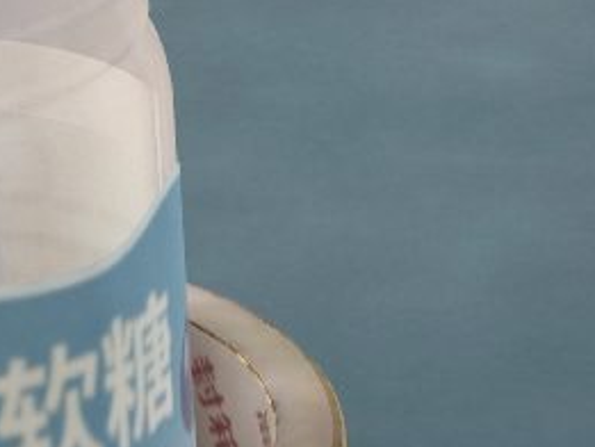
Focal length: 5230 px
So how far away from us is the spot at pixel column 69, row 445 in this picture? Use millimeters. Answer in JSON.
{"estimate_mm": 513}

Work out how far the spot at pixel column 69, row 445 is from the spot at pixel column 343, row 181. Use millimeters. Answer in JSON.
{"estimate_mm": 206}

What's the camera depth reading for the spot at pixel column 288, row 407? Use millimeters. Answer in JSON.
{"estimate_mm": 543}

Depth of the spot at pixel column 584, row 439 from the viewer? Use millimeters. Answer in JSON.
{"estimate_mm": 644}

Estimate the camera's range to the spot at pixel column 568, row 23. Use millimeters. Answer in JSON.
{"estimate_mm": 760}

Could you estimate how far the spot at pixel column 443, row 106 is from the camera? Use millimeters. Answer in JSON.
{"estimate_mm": 736}

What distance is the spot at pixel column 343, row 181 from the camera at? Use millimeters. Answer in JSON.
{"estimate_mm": 715}

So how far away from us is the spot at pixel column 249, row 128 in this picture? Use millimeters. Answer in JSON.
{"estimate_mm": 732}

